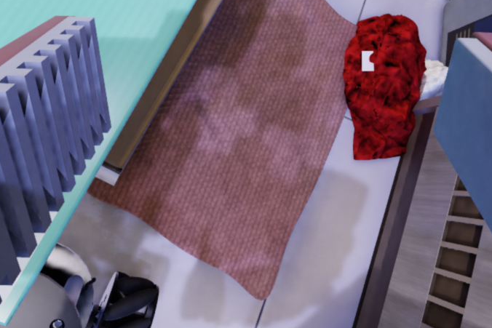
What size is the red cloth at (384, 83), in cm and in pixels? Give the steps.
True size ≈ 29.8 cm
Edges: (384, 14), (384, 158)
Size in the image = 158 − 14 = 144 px
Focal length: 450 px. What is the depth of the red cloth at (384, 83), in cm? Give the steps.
Distance = focal length × true size / size in the image = 450 × 29.8 / 144 = 93.1 cm
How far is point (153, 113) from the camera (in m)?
0.217
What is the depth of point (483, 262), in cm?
59.7
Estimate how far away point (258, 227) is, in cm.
79.2
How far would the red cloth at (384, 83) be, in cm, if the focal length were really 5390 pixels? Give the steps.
Distance = focal length × true size / size in the image = 5390 × 29.8 / 144 = 1115.4 cm
